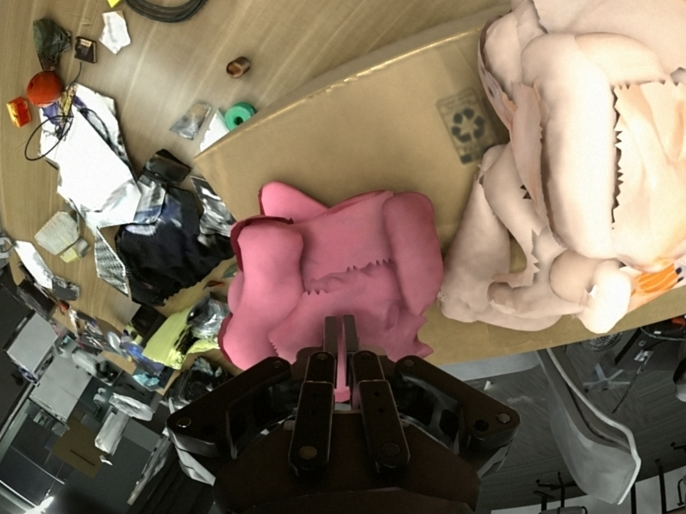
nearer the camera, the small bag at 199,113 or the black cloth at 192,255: small bag
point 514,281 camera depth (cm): 23.3
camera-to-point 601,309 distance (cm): 19.0
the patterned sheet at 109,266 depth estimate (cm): 81.7
